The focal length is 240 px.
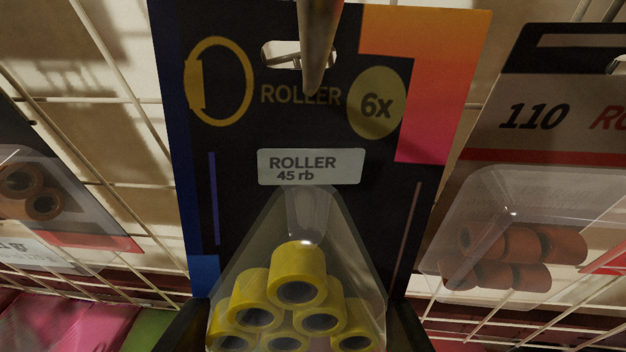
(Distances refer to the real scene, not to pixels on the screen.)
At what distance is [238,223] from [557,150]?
0.11 metres

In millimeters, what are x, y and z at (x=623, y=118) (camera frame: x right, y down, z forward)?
(95, -18, 74)

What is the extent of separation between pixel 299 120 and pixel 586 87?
83 mm

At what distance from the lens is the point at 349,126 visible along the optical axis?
6.2 centimetres

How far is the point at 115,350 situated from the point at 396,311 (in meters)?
0.31

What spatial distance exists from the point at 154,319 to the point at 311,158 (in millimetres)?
304

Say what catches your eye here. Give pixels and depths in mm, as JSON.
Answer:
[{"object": "wire rack", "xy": [13, 83], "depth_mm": 97}]

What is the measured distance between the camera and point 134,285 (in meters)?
0.26

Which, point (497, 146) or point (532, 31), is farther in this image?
point (497, 146)

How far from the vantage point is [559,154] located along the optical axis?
0.279 ft

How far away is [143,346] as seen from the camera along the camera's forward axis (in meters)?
0.24

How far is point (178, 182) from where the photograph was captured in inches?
2.71

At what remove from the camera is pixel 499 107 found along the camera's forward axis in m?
0.08

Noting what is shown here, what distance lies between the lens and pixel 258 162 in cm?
6.3

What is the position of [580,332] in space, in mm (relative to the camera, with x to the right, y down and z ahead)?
(237, 139, 214)

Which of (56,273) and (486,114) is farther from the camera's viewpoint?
(56,273)

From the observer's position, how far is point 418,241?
0.261 feet

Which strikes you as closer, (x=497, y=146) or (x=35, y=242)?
(x=497, y=146)
